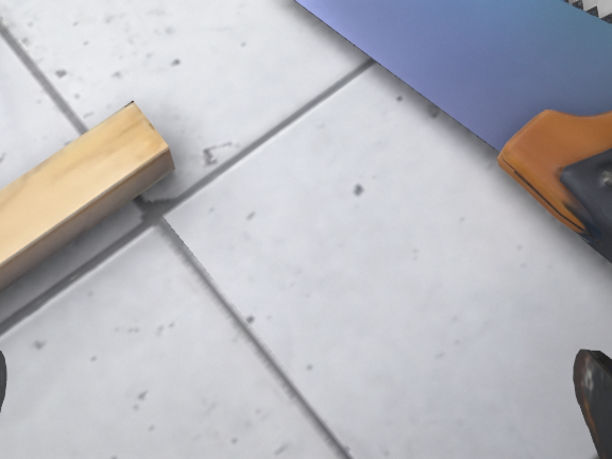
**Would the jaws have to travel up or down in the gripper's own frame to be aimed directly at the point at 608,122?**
down

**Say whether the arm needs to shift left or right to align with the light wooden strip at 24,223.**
left

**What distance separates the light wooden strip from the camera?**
341 mm

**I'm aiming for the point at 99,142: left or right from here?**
left

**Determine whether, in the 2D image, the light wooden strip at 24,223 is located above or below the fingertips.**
above

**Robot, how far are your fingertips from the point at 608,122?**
292 mm

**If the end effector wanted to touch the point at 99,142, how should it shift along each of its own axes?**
left: 73 mm, down: 63 mm, forward: 226 mm

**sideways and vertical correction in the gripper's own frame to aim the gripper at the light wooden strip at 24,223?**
left: 101 mm, down: 87 mm

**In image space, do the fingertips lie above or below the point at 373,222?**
below

